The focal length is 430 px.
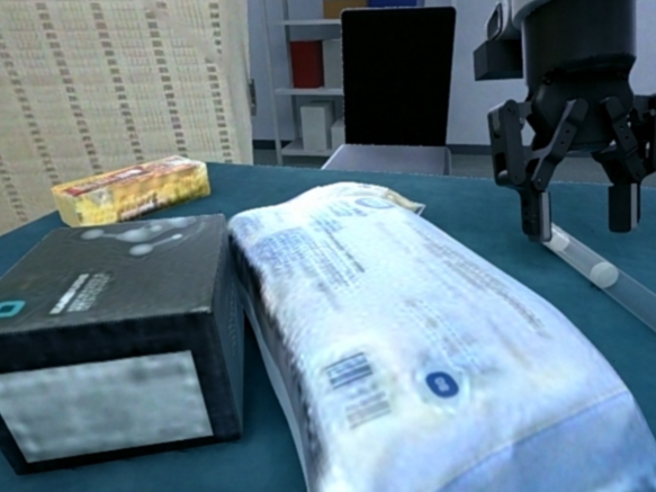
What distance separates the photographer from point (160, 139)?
715 mm

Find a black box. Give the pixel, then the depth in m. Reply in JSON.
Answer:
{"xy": [111, 351], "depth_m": 0.179}

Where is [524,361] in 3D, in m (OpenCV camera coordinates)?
(0.066, 0.039, 0.138)

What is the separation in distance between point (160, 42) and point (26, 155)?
27.1cm

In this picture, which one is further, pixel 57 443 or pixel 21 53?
pixel 21 53

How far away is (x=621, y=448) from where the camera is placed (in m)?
0.13

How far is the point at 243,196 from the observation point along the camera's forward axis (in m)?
0.53

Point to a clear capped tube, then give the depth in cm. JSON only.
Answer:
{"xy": [585, 260], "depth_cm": 31.8}

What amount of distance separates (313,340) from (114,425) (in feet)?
0.36

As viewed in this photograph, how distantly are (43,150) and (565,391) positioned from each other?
78.7 centimetres

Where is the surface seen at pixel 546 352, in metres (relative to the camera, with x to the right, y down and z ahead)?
(0.075, 0.037, 0.141)

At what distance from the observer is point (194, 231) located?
248 mm

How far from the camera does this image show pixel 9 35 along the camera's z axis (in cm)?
63.7

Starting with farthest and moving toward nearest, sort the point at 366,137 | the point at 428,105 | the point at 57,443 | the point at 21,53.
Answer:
the point at 366,137, the point at 428,105, the point at 21,53, the point at 57,443

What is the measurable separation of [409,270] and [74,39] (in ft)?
2.20

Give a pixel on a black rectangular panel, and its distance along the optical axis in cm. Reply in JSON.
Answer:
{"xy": [415, 71], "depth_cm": 156.8}

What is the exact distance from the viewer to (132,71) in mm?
672

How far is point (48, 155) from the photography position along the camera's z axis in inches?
27.81

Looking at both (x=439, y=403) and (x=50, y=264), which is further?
(x=50, y=264)

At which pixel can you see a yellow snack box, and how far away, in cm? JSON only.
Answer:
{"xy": [172, 181], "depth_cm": 50.1}

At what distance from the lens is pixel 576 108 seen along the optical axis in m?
0.30
